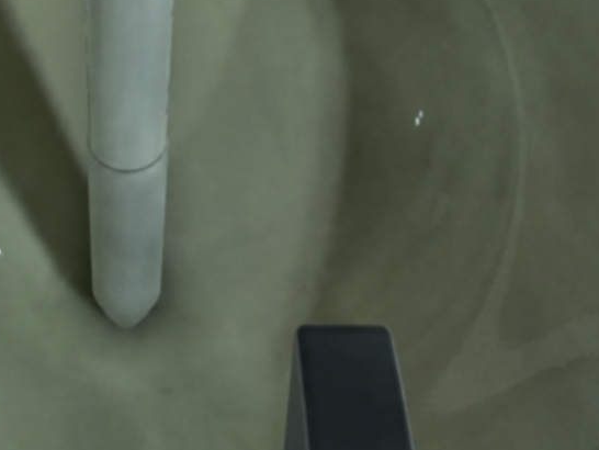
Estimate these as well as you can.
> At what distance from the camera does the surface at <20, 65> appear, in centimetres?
21.8 cm
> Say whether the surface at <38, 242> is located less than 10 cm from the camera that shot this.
No
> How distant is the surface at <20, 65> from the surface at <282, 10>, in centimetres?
4.0 cm
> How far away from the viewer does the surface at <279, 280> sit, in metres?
0.236 m
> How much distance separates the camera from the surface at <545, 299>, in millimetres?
209 mm
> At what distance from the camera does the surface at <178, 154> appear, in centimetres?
22.8 cm
